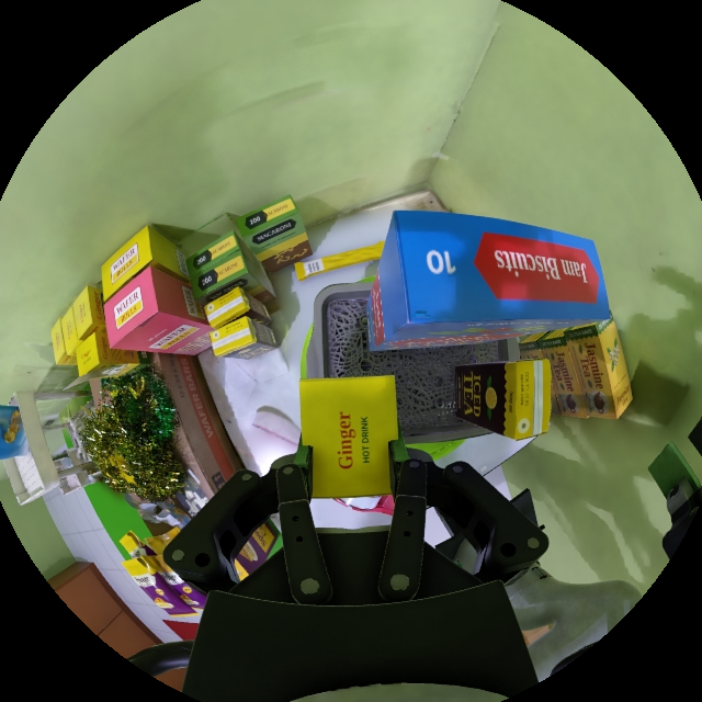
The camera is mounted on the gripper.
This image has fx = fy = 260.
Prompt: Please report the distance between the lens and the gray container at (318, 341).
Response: about 28.7cm

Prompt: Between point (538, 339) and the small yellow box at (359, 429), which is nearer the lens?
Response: the small yellow box at (359, 429)

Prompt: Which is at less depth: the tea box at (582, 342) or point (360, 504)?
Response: the tea box at (582, 342)

